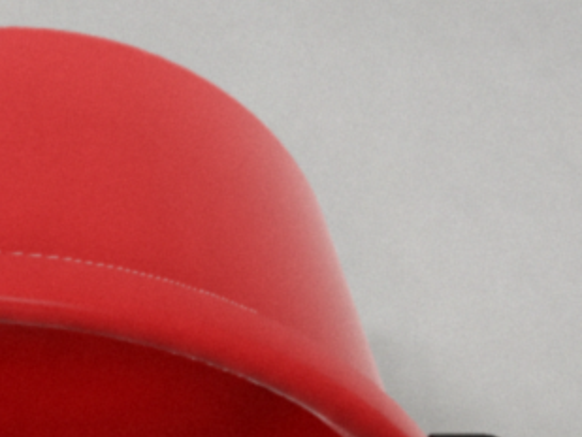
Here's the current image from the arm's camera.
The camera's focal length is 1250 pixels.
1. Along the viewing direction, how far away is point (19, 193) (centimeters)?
7.9 centimeters
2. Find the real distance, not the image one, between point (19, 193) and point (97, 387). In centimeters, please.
5.1 centimeters
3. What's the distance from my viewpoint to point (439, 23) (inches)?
7.9 inches
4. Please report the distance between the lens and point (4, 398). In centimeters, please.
12.6 centimeters
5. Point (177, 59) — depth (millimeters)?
193 millimeters
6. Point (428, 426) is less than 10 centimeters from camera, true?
no
